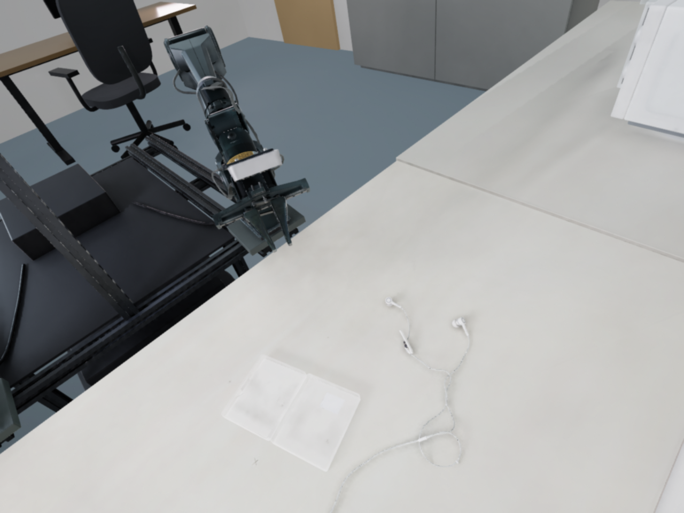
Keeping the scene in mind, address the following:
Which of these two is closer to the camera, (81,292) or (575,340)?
(575,340)

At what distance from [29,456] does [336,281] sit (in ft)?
1.806

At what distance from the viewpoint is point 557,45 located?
1330 millimetres

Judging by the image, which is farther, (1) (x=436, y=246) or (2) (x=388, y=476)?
(1) (x=436, y=246)

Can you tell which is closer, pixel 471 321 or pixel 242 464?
pixel 242 464

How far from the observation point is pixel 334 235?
81.8cm

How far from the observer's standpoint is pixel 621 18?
1410mm

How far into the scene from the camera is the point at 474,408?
0.521 metres

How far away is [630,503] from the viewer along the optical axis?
16.65 inches

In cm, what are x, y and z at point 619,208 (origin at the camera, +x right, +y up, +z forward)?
(53.9, 9.4, 73.5)

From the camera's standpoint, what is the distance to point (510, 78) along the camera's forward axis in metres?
1.207

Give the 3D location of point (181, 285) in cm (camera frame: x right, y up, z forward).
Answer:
(-34.1, -6.1, 80.3)

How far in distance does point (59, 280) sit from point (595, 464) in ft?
3.466

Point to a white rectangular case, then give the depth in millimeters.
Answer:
(271, 385), 590 millimeters

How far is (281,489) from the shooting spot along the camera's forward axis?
48.8 centimetres

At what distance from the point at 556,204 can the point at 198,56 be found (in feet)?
2.475

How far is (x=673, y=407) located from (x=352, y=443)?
1.361ft

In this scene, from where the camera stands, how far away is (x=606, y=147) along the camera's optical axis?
875 mm
